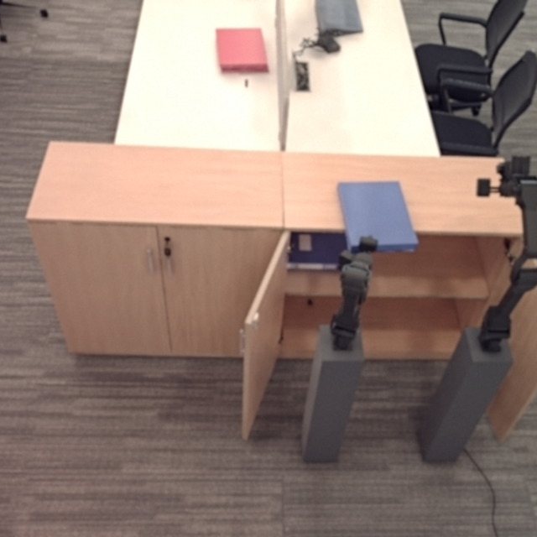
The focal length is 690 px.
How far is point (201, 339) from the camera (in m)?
2.969
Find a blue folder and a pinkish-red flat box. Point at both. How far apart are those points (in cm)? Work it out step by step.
Blue folder: at (363, 205), depth ≈ 248.8 cm
Pinkish-red flat box: at (243, 49), depth ≈ 330.7 cm
Difference in the image plane ≈ 96.4 cm
Depth difference = 330.7 − 248.8 = 81.9 cm
Total distance = √(difference in the image plane² + depth difference²) = √(96.4² + 81.9²) = 126.5 cm
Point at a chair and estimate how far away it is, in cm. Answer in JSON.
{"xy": [506, 102], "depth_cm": 345.4}
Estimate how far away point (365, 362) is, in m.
3.150
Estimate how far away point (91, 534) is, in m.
2.573
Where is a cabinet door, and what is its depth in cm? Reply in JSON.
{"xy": [263, 343], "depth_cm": 255.5}
